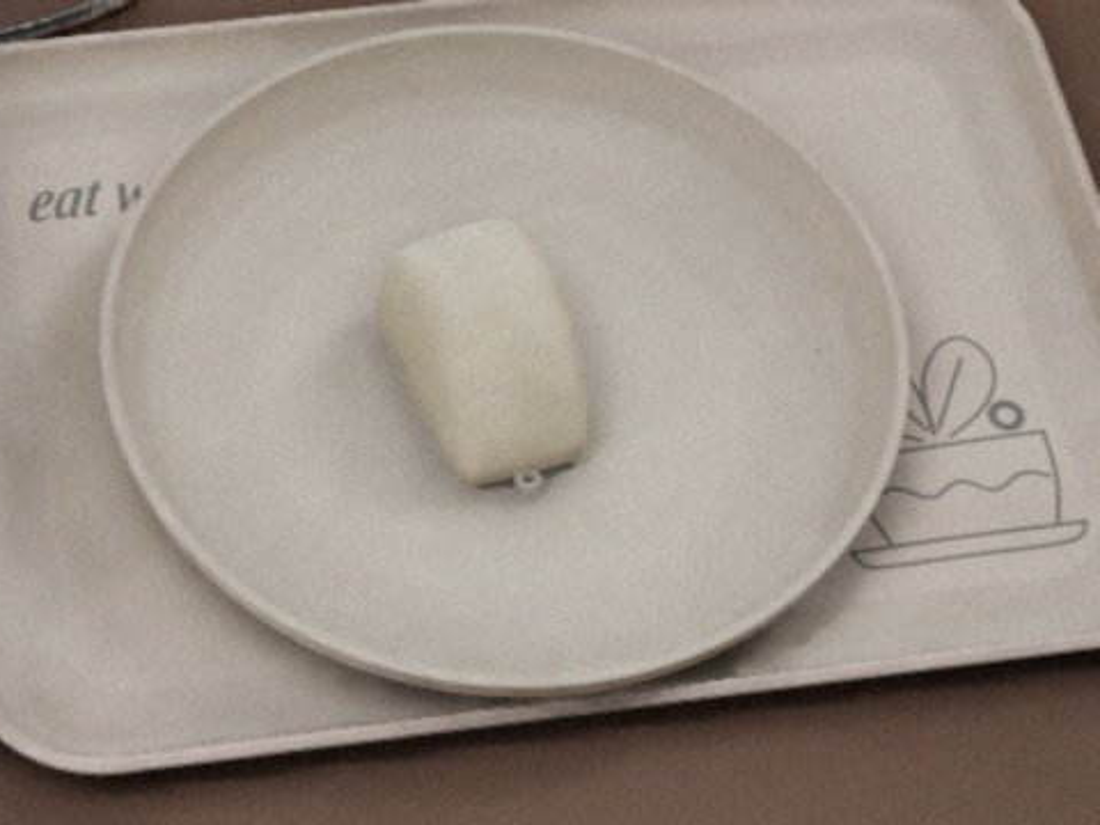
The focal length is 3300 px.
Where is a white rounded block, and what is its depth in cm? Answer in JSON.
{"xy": [507, 404], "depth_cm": 79.1}
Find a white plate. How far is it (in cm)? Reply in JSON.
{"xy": [250, 338], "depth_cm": 83.3}
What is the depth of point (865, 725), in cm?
78.7
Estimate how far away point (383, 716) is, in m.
0.78
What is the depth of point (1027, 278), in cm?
85.9
